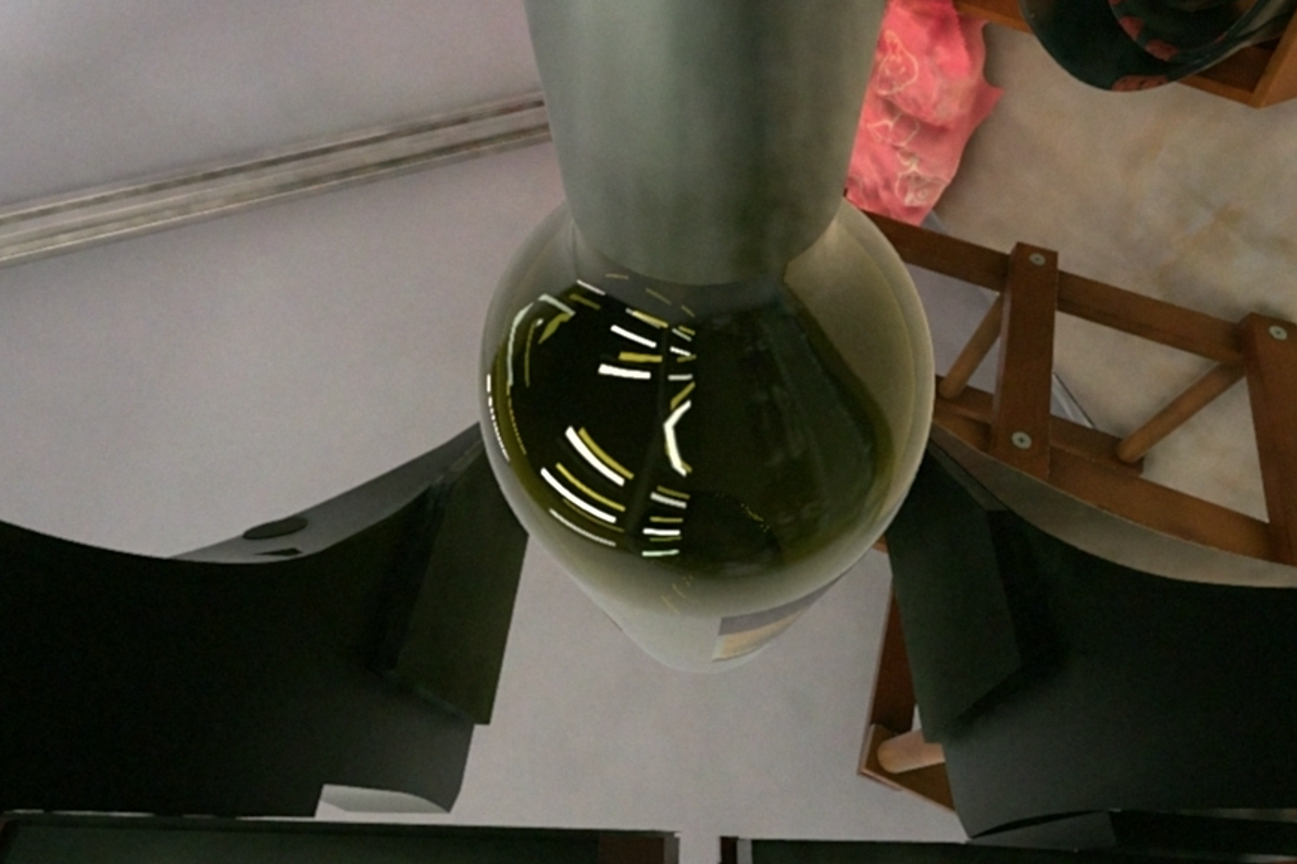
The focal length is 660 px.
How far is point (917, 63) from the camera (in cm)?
37.1
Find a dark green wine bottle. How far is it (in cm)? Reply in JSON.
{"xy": [667, 329], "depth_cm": 7.0}
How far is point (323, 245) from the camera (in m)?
0.51
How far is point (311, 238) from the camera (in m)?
0.51
